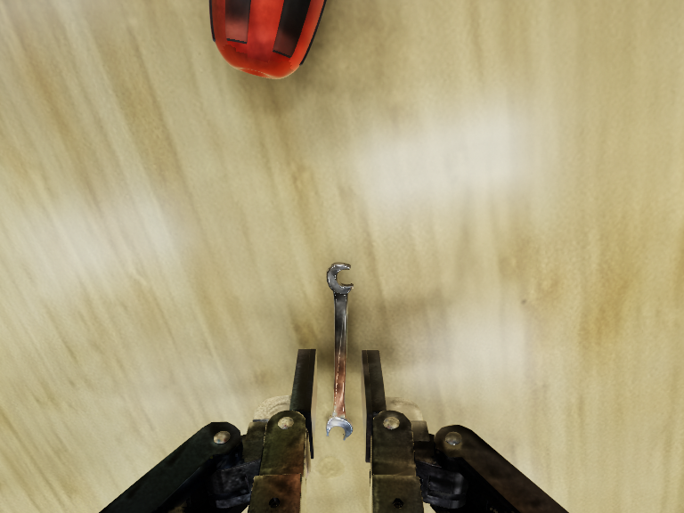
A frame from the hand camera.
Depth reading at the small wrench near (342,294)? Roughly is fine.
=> Roughly 17 cm.
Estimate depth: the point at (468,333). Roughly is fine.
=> Roughly 18 cm.
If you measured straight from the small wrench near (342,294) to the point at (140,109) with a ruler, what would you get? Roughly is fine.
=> Roughly 10 cm.
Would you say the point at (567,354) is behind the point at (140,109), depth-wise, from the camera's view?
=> Yes.
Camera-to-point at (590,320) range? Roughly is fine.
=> Roughly 17 cm.
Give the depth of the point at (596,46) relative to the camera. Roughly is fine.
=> Roughly 14 cm.
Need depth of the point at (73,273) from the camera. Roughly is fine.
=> Roughly 17 cm.
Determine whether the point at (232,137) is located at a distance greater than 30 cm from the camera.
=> No.
